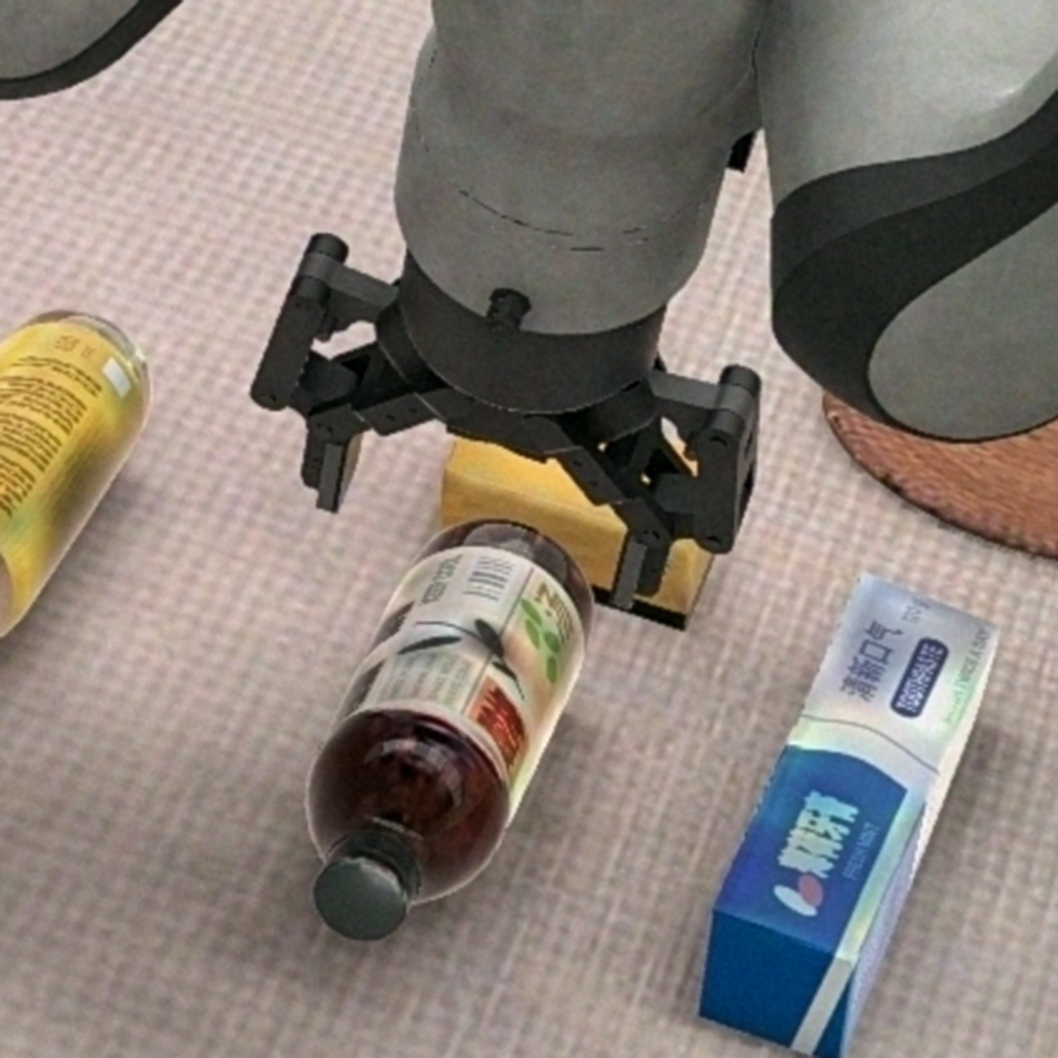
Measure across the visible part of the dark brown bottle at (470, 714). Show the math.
Physical size ≈ 6.2 cm
Opposite edges: (361, 663), (543, 749)
Size in pixels = √((543 - 361)² + (749 - 663)²) = 201 px
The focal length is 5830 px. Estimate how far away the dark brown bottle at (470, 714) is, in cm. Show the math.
Distance from the camera = focal length × physical size / size in pixels = 5830 × 6.2 / 201 = 179.8 cm
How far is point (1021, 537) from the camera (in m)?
2.04
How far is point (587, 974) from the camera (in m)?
1.78
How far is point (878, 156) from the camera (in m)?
1.46
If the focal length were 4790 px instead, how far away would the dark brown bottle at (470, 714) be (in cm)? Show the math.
Distance from the camera = focal length × physical size / size in pixels = 4790 × 6.2 / 201 = 147.8 cm
